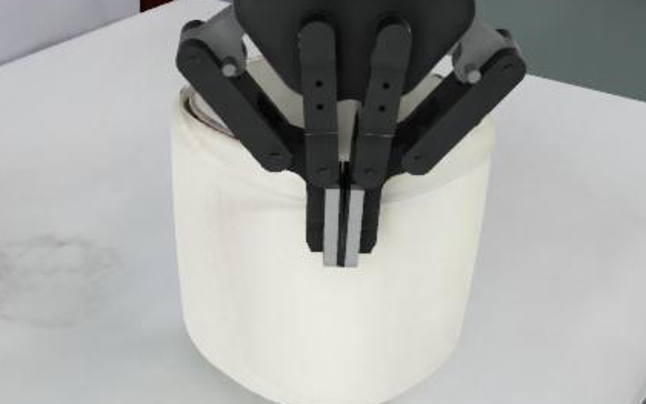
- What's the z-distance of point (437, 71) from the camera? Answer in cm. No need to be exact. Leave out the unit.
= 103
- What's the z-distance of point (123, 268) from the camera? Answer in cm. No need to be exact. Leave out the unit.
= 70
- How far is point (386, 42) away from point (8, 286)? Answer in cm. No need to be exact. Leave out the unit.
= 36
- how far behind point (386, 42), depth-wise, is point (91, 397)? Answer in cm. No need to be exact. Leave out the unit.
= 19
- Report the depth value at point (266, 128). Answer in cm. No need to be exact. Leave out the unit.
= 42
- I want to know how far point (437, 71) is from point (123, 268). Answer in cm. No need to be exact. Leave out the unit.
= 42
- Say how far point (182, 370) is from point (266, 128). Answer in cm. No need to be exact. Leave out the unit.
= 23
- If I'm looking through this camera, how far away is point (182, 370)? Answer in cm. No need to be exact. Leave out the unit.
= 61
